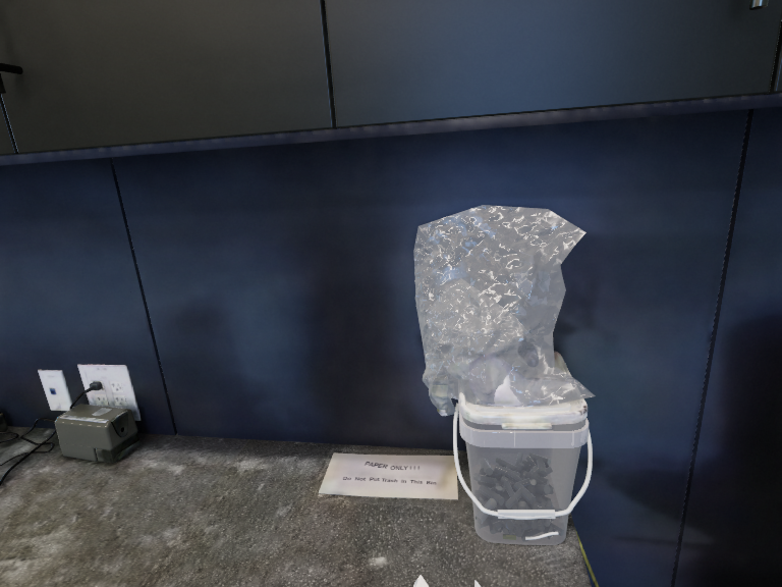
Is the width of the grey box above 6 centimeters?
yes
